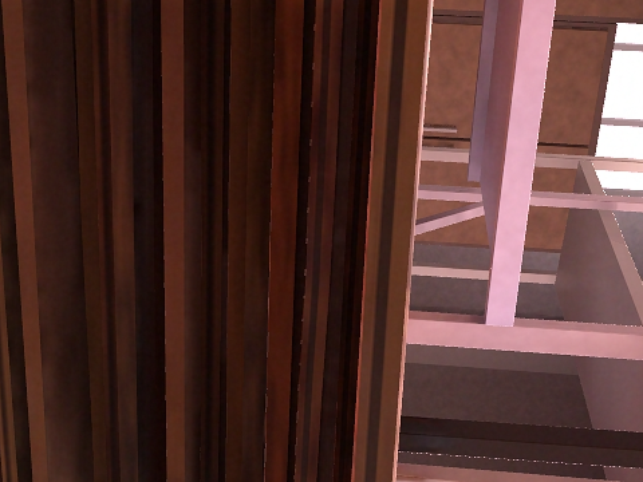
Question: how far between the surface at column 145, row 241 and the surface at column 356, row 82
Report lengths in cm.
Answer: 3.4 centimetres

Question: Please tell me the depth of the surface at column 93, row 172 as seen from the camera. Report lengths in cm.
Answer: 14.6 centimetres

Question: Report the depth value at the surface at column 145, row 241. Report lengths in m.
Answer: 0.131 metres

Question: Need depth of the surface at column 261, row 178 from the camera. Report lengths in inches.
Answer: 4.6 inches

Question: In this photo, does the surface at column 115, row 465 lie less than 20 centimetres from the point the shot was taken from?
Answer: Yes

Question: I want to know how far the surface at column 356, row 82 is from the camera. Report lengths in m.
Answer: 0.130 metres

